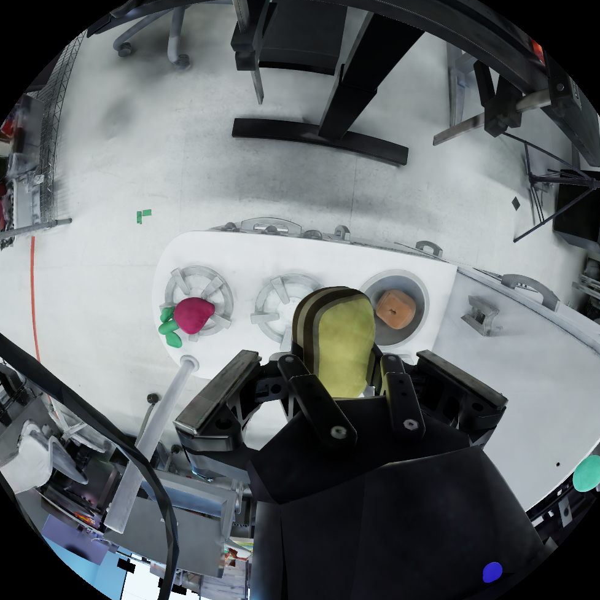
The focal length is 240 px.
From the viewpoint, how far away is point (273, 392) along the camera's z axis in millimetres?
117

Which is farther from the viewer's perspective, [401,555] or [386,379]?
[386,379]

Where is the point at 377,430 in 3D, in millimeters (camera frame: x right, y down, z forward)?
(28, 47, 75)

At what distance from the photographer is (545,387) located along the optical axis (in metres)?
0.178

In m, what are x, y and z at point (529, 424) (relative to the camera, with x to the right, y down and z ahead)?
(0.303, 0.162, 0.185)

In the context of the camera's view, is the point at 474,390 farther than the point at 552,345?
No

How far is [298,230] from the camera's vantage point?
483 millimetres

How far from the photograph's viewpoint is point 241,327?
430mm

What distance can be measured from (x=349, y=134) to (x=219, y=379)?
83.1 centimetres

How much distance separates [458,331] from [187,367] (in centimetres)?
52.6

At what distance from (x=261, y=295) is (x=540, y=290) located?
1.463 feet

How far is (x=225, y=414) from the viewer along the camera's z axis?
0.253 ft

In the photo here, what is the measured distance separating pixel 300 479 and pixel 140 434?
1.222m

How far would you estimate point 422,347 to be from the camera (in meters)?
0.464

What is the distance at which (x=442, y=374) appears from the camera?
10.4cm

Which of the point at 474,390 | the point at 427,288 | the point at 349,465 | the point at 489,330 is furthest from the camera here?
the point at 427,288

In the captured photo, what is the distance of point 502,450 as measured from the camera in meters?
0.216

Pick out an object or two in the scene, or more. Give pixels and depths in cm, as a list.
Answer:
- office chair (181, 61): 48.5 cm
- toy fridge door (570, 322): 16.6 cm
- pink radish plush (196, 309): 36.1 cm
- brown plush toy (391, 310): 43.7 cm
